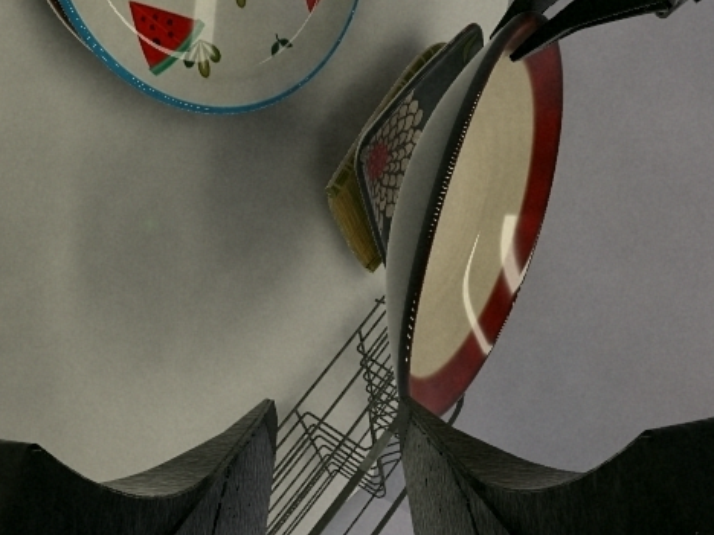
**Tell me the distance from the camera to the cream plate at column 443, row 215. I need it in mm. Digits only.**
233

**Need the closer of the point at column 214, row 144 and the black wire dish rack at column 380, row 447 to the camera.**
point at column 214, row 144

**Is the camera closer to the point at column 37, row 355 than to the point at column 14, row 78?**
No

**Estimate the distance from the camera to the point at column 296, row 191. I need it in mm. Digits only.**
360

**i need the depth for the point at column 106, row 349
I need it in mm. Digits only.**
257

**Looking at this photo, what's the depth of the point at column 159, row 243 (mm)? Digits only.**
267

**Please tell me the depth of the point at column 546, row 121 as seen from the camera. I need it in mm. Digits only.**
268

